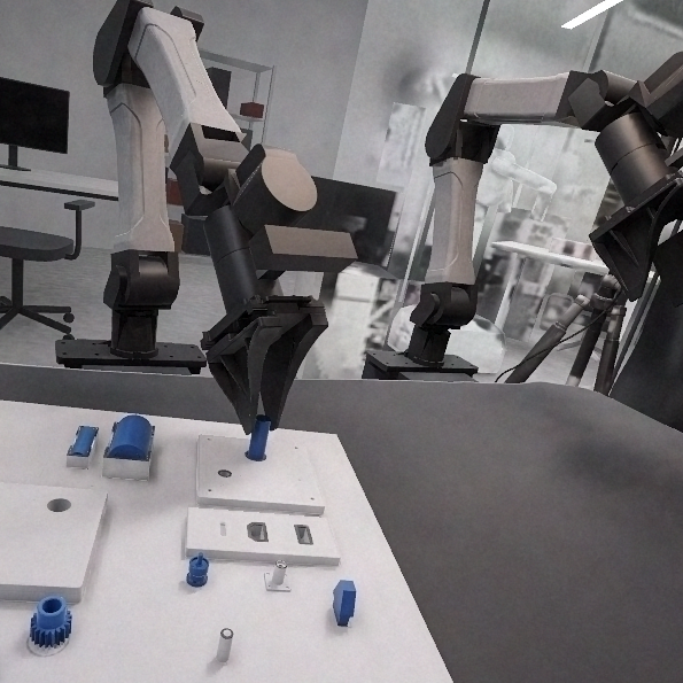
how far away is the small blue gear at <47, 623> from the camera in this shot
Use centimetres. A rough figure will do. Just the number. 28
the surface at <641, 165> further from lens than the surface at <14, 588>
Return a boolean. True
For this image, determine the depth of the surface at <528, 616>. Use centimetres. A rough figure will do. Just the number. 43
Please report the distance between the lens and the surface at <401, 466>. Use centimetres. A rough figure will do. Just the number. 61
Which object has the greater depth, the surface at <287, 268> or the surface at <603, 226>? surface at <603, 226>
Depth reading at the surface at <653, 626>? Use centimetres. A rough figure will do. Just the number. 45
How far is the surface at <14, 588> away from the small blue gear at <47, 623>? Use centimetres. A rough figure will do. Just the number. 4
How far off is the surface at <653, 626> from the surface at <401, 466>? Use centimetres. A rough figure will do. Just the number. 25
